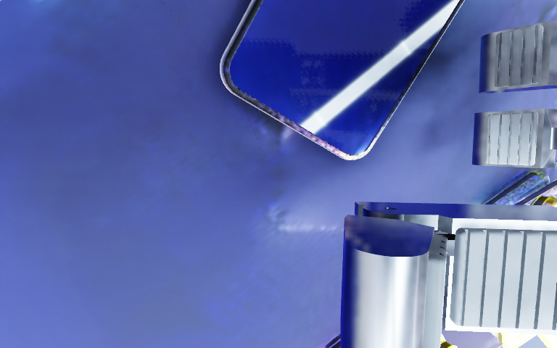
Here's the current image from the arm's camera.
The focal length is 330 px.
How far is the spot at pixel (526, 146) from where the picture was taken? A rough figure will do. approximately 13 cm
Which is the more distant of the spot at pixel (358, 283) and the spot at pixel (372, 108)? the spot at pixel (372, 108)
how far is the spot at pixel (389, 20) from the spot at pixel (358, 283) in real life
A rough figure will do. approximately 12 cm
Distance of the spot at pixel (493, 82) from the lens? A rough figure will do. approximately 13 cm
